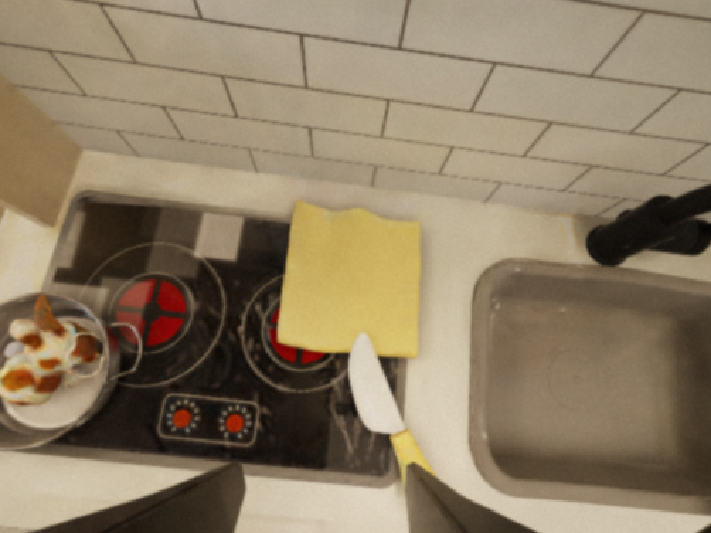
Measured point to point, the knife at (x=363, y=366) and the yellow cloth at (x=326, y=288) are 2.6 inches apart.
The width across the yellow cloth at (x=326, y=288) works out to 4.1 inches.
